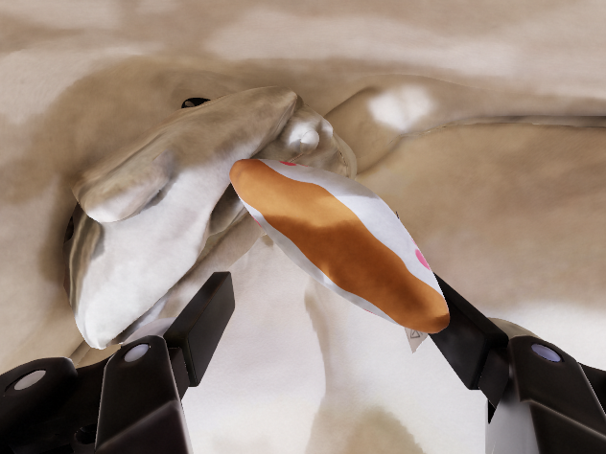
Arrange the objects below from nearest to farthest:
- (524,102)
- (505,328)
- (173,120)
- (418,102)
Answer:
(505,328) < (173,120) < (524,102) < (418,102)

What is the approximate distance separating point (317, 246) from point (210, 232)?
56 millimetres

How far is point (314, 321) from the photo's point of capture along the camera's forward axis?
184 millimetres

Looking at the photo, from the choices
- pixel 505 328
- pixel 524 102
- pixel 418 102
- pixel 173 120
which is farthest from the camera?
pixel 418 102

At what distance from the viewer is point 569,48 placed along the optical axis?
0.107ft

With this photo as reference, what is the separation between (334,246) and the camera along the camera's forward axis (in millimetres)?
76

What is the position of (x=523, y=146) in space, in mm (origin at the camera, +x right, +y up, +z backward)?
(153, 56, -138)

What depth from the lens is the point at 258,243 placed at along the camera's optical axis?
260mm

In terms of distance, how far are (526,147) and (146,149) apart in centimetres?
22.0

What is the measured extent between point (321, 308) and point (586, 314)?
0.156 meters

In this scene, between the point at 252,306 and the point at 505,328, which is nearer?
the point at 505,328

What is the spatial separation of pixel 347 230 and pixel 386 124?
27.5cm

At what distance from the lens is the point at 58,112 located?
0.229 feet

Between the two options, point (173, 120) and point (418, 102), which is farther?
point (418, 102)

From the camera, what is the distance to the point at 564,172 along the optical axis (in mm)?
109

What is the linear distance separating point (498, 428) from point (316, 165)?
17.9cm

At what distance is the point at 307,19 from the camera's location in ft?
0.134

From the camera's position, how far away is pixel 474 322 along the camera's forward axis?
0.200 feet

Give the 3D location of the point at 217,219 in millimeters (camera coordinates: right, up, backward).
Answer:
(-42, 3, -97)

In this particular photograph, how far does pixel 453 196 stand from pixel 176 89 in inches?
9.16

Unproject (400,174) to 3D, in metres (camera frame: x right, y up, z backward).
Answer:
(0.122, 0.065, -0.248)

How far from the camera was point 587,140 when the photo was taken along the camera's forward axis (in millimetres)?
107

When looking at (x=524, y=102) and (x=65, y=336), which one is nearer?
(x=65, y=336)
